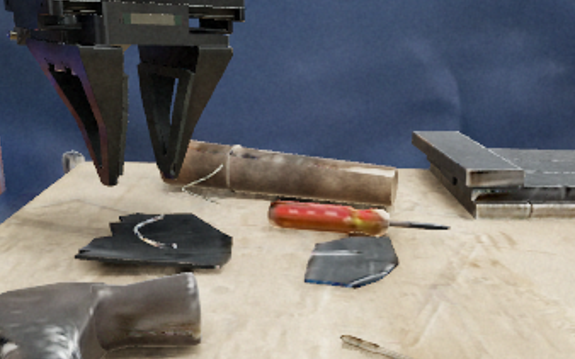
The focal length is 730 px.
### Determine whether the black scrap @ (126, 244) or the brown rod @ (203, 162) is closer to the camera.
A: the brown rod B: the black scrap
B

### What depth would a depth sensor at the camera report for the spot at pixel (250, 75)?
A: 28.7 centimeters B: 68.1 centimeters C: 18.6 centimeters D: 44.2 centimeters
B

### Estimate the distance that separates the dark metal plate @ (553, 184) and the spot at pixel (148, 58).
A: 80.2 centimeters B: 47.4 centimeters C: 135.7 centimeters D: 28.0 centimeters
D

### how far between the black scrap @ (126, 244) and the brown rod @ (203, 162)
A: 12.4 centimeters B: 6.4 centimeters
A

